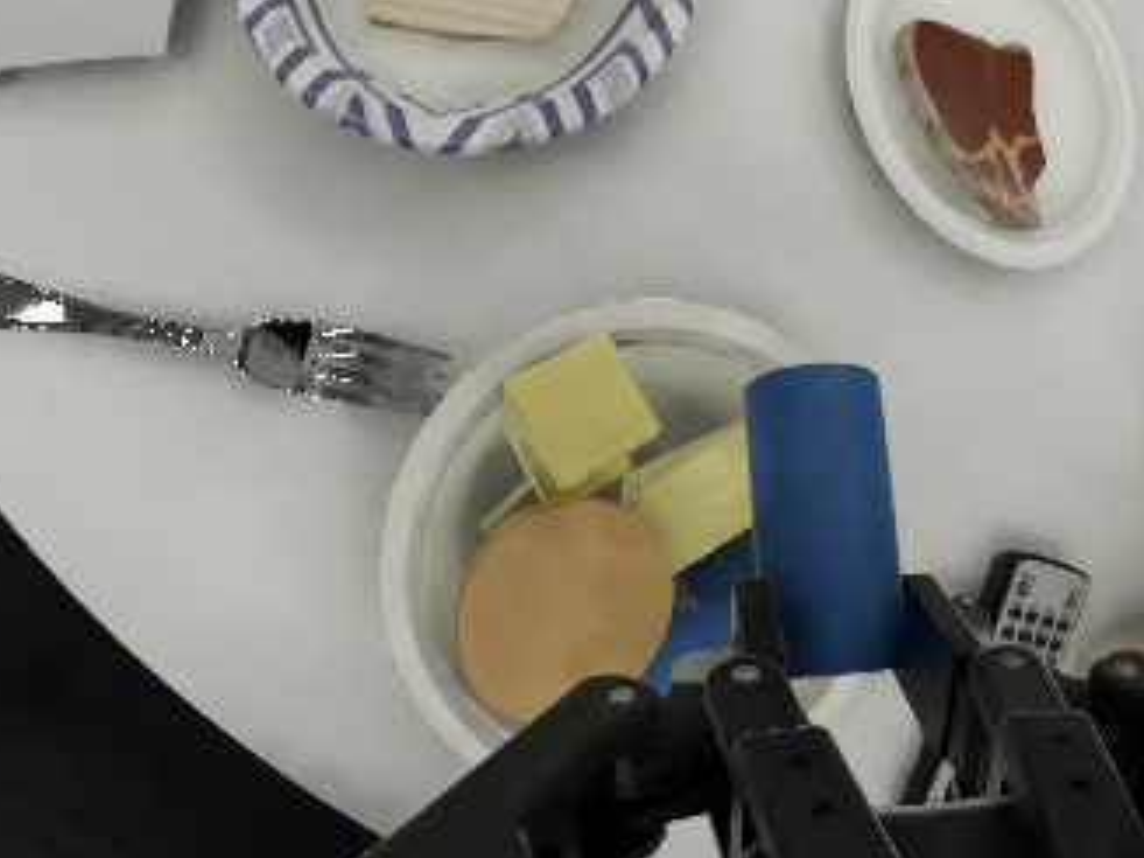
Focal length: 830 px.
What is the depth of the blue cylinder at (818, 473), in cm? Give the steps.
Actual size ~ 6.0 cm
Endpoints: (808, 364), (839, 675)
Size in the image = sqrt((839 - 808)**2 + (675 - 364)**2) = 313 px
Depth = focal length * actual size / size in the image = 830 * 6.0 / 313 = 15.9 cm
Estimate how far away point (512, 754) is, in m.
0.100
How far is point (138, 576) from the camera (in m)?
0.244
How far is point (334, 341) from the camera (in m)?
0.253
